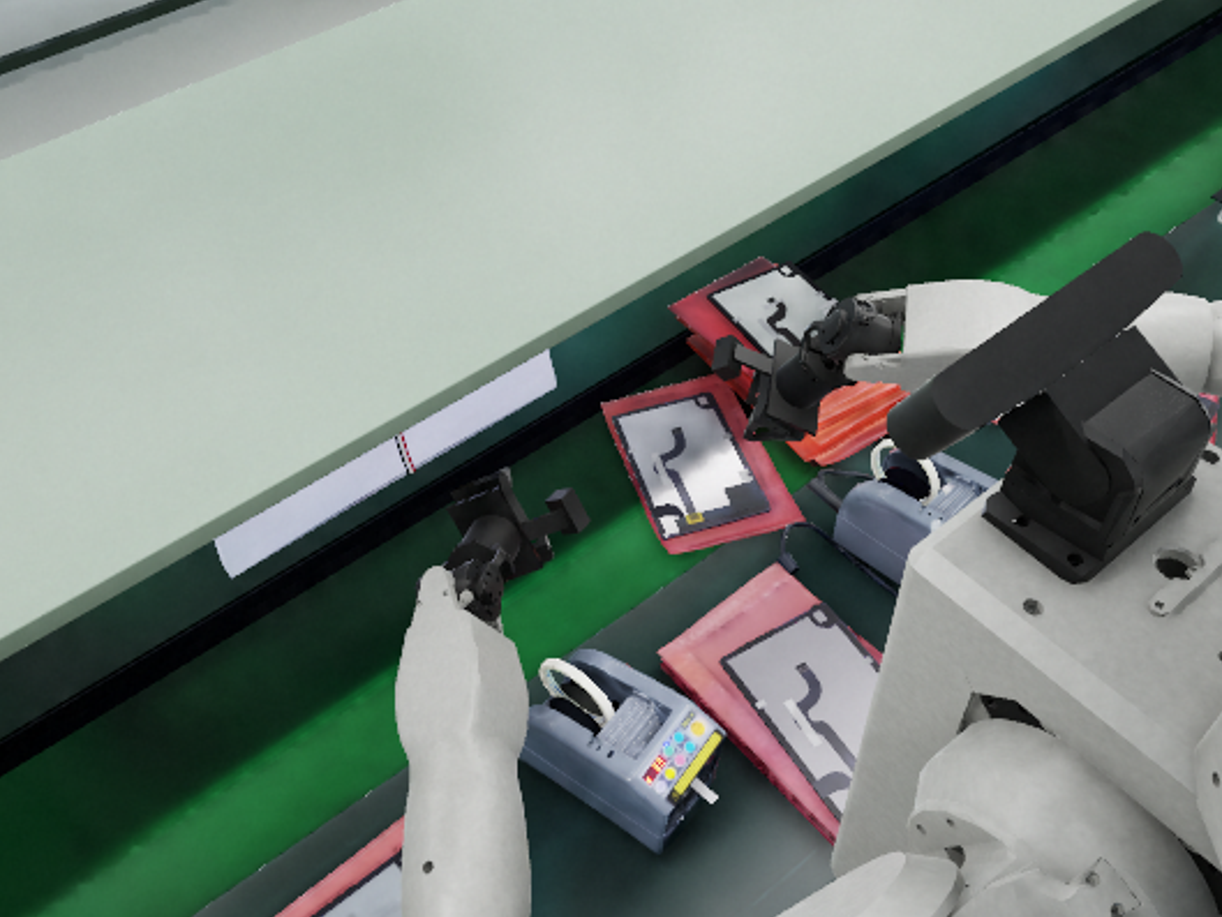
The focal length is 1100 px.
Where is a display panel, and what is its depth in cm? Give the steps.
Location: (691, 444)
Opposite edges: (640, 485), (738, 444)
Span in the image = sqrt((738 - 640)**2 + (485 - 444)**2) = 106 px
Real span ~ 15.2 cm
Distance from the camera = focal length * real span / span in the image = 1100 * 15.2 / 106 = 157.7 cm
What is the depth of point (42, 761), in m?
1.28
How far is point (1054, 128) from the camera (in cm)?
204.9
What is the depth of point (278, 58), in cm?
131.0
